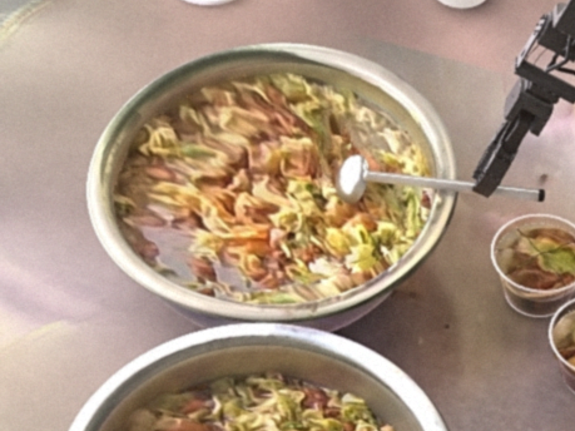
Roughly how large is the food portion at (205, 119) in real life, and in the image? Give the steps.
Actual size ≈ 15.0 cm
Endpoints: (171, 134), (264, 94)
Apparent size = √((264 - 171)² + (134 - 94)²) = 101 px
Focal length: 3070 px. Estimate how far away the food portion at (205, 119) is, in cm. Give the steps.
Distance = focal length × actual size / apparent size = 3070 × 15.0 / 101 = 455.9 cm
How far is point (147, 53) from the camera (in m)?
4.736
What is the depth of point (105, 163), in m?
4.375
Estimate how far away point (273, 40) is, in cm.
477.0
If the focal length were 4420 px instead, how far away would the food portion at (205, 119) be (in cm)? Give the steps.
Distance = focal length × actual size / apparent size = 4420 × 15.0 / 101 = 656.4 cm
